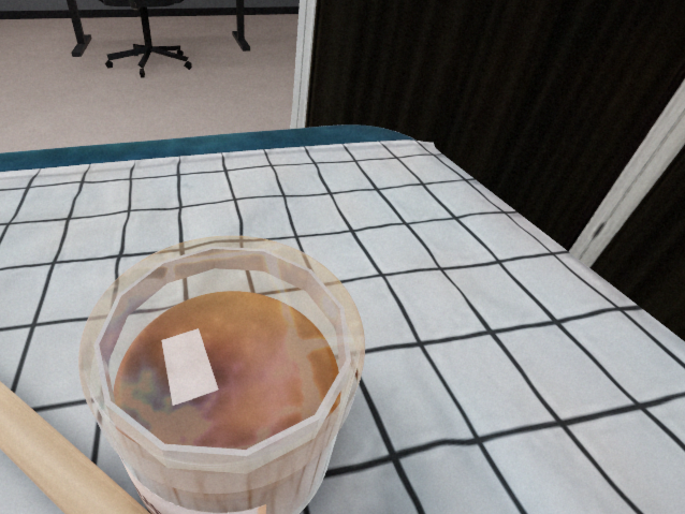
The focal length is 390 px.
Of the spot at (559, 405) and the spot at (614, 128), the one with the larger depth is the spot at (614, 128).
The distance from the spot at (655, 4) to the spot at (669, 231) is 34 cm.
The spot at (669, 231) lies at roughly 75 cm from the camera.
